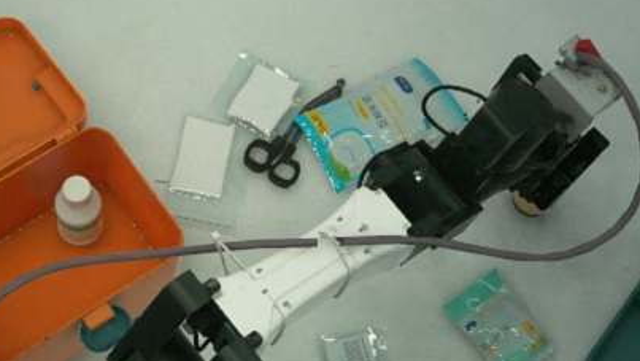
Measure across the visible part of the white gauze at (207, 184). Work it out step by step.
Physical size ≈ 12.1 cm
Edges: (196, 228), (223, 122)
Apparent size = √((223 − 196)² + (228 − 122)²) = 109 px
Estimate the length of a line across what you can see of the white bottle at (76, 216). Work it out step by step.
Physical size ≈ 4.3 cm
Edges: (57, 218), (101, 214)
Apparent size = √((101 − 57)² + (218 − 214)²) = 44 px
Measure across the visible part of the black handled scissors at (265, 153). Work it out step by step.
Physical size ≈ 5.0 cm
Edges: (244, 152), (292, 156)
Apparent size = √((292 − 244)² + (156 − 152)²) = 48 px
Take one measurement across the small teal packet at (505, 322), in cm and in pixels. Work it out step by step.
Physical size ≈ 6.2 cm
Edges: (476, 345), (523, 310)
Apparent size = √((523 − 476)² + (345 − 310)²) = 59 px
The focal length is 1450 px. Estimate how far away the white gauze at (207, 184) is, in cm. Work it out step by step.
Depth = focal length × physical size / apparent size = 1450 × 12.1 / 109 = 161.0 cm
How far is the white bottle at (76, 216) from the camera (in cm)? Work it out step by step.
Depth = focal length × physical size / apparent size = 1450 × 4.3 / 44 = 141.7 cm
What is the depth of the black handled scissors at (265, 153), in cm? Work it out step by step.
Depth = focal length × physical size / apparent size = 1450 × 5.0 / 48 = 151.0 cm
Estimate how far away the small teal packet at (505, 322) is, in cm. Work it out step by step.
Depth = focal length × physical size / apparent size = 1450 × 6.2 / 59 = 152.4 cm
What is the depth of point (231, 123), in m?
1.54
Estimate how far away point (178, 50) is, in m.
1.57
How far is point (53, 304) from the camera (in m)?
1.44
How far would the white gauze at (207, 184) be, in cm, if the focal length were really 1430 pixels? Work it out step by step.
Depth = focal length × physical size / apparent size = 1430 × 12.1 / 109 = 158.7 cm
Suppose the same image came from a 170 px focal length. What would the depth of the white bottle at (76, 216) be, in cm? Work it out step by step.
Depth = focal length × physical size / apparent size = 170 × 4.3 / 44 = 16.6 cm
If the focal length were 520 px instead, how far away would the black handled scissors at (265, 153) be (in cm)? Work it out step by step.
Depth = focal length × physical size / apparent size = 520 × 5.0 / 48 = 54.2 cm
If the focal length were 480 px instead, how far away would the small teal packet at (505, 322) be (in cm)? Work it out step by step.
Depth = focal length × physical size / apparent size = 480 × 6.2 / 59 = 50.4 cm
